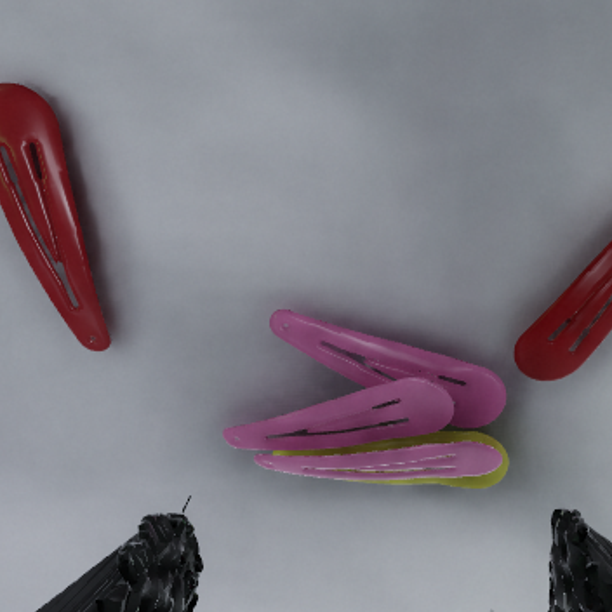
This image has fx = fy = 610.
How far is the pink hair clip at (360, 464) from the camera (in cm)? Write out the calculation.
Actual size ≈ 4.1 cm
Edge pixels: (274, 470), (502, 456)
Size in the image = √((502 - 274)² + (470 - 456)²) = 228 px
Depth = focal length × actual size / size in the image = 610 × 4.1 / 228 = 11.0 cm
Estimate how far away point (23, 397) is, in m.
0.113
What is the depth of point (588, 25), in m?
0.088
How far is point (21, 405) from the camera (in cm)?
11.4
